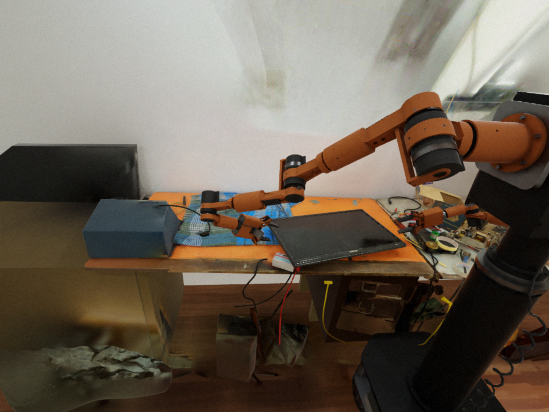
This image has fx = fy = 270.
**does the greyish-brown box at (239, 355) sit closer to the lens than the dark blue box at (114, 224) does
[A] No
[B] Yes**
[A] No

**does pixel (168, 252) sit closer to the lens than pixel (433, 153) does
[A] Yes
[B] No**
[B] No

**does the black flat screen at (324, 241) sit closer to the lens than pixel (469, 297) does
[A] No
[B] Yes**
[A] No

